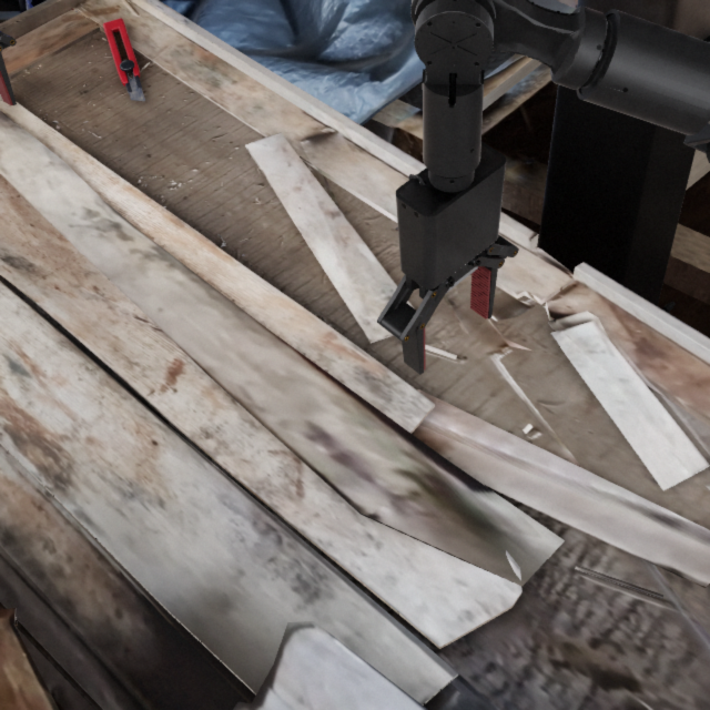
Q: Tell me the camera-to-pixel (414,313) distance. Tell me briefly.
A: The estimated depth of pixel (414,313) from the camera is 3.5 feet.
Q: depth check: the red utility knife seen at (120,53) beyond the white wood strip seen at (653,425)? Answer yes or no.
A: Yes
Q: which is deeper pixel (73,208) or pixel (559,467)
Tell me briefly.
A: Comparing pixel (73,208) with pixel (559,467), the object at greater depth is pixel (73,208).
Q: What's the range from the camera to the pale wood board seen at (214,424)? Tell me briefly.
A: The camera is separated from the pale wood board seen at (214,424) by 4.0 feet.
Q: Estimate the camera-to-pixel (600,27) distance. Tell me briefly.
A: The depth of pixel (600,27) is 2.9 feet.
